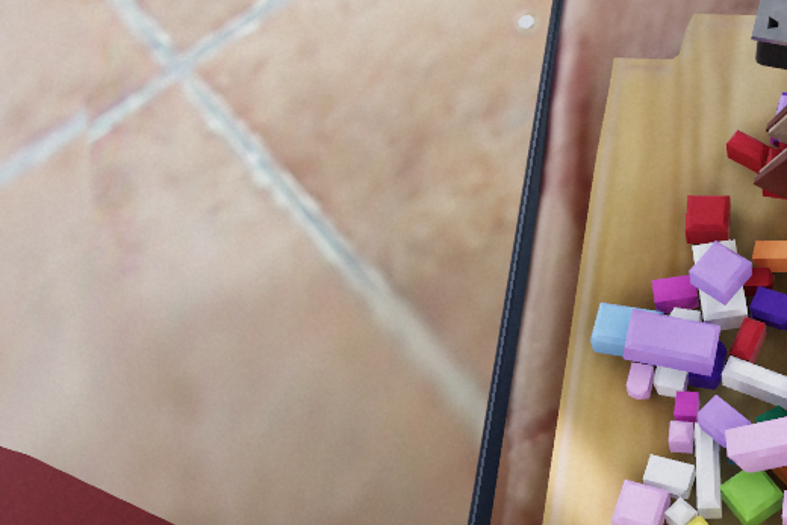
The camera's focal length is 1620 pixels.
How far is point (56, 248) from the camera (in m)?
1.28
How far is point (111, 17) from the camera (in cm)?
139.6
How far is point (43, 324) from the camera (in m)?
1.25
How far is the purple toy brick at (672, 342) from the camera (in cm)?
57.0
